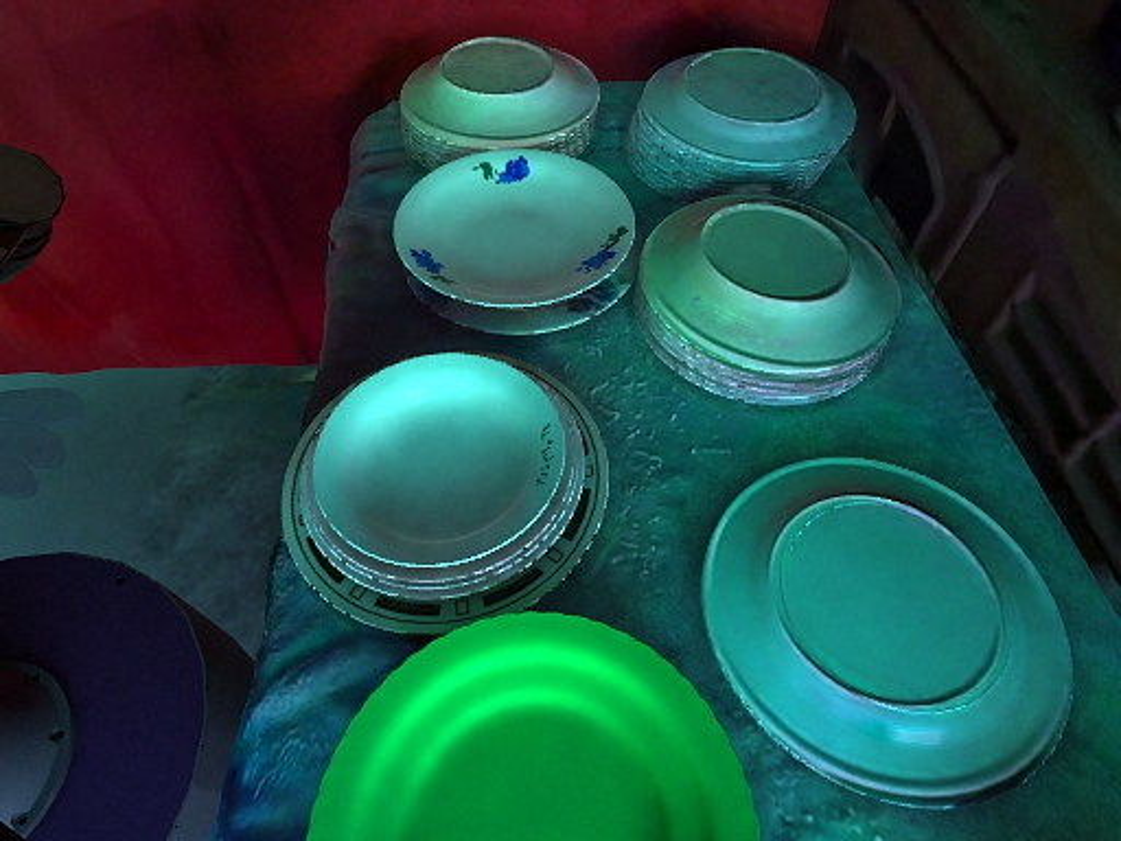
Question: how far between the upturned plate at 898,644 and the upturned soup dish at 806,263
Answer: 32.9 centimeters

Question: What's the actual width of the upturned soup dish at 806,263?
Answer: 24.1 centimeters

Question: Need to know the nearer one: the upturned plate at 898,644 or the upturned soup dish at 806,263.
Answer: The upturned plate

